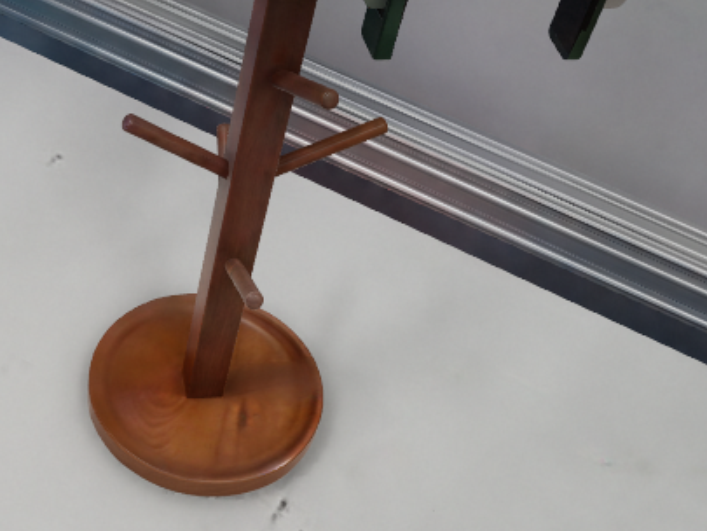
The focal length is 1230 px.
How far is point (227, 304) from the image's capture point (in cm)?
69.8

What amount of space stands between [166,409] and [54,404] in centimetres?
7.1

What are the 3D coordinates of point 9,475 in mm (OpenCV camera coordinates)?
(-201, 123, 711)

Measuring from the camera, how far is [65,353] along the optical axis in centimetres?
78.1

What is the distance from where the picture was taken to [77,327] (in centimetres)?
79.8

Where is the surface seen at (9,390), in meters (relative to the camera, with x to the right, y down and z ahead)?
(-0.213, 0.077, 0.752)

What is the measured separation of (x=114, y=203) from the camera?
88.3cm

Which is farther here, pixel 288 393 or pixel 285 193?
pixel 285 193

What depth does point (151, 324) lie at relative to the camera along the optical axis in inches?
31.10

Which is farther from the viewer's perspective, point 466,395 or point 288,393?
point 466,395

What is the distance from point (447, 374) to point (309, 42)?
41.9 centimetres

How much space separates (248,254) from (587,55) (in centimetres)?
46.5

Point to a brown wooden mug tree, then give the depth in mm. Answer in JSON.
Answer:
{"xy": [215, 358], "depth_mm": 732}

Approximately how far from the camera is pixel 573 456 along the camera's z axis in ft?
2.663

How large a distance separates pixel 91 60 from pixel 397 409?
621 millimetres

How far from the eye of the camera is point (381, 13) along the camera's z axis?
51.9cm

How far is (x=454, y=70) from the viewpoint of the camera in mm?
1088
